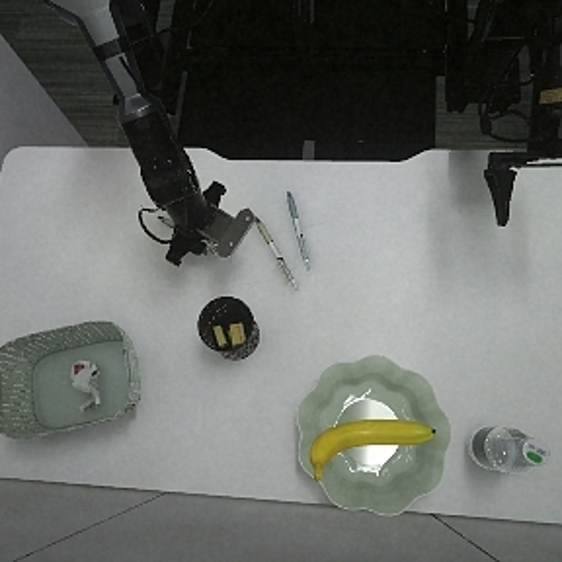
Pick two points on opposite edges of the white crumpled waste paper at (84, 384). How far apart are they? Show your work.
Actual size: about 8.0 cm
Opposite edges: (84, 361), (84, 411)
Apparent size = 411 - 361 = 50 px
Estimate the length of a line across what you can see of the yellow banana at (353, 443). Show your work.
Actual size: about 16.3 cm
Opposite edges: (310, 459), (415, 421)
Apparent size = sqrt((415 - 310)^2 + (459 - 421)^2) = 112 px
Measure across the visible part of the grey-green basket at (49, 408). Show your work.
Actual size: about 16.7 cm
Opposite edges: (51, 329), (73, 429)
Apparent size = sqrt((73 - 51)^2 + (429 - 329)^2) = 102 px
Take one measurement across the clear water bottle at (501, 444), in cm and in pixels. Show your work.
Actual size: about 5.7 cm
Opposite edges: (501, 425), (501, 471)
Apparent size = 471 - 425 = 46 px
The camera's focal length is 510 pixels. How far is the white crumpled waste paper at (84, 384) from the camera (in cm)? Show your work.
Depth = focal length * actual size / apparent size = 510 * 8.0 / 50 = 81.6 cm
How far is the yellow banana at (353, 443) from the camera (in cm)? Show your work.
Depth = focal length * actual size / apparent size = 510 * 16.3 / 112 = 74.2 cm
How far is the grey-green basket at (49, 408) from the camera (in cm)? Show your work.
Depth = focal length * actual size / apparent size = 510 * 16.7 / 102 = 83.5 cm
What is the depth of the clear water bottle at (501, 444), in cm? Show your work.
Depth = focal length * actual size / apparent size = 510 * 5.7 / 46 = 63.2 cm
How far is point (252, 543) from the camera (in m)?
0.494
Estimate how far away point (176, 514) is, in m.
0.624
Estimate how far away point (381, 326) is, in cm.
82.2
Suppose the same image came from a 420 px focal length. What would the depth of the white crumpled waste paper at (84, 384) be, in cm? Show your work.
Depth = focal length * actual size / apparent size = 420 * 8.0 / 50 = 67.2 cm
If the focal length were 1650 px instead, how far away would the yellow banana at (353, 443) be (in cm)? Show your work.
Depth = focal length * actual size / apparent size = 1650 * 16.3 / 112 = 240.1 cm
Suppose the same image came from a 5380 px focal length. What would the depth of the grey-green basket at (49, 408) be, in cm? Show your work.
Depth = focal length * actual size / apparent size = 5380 * 16.7 / 102 = 880.8 cm
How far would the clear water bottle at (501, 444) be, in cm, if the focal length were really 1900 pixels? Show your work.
Depth = focal length * actual size / apparent size = 1900 * 5.7 / 46 = 235.4 cm
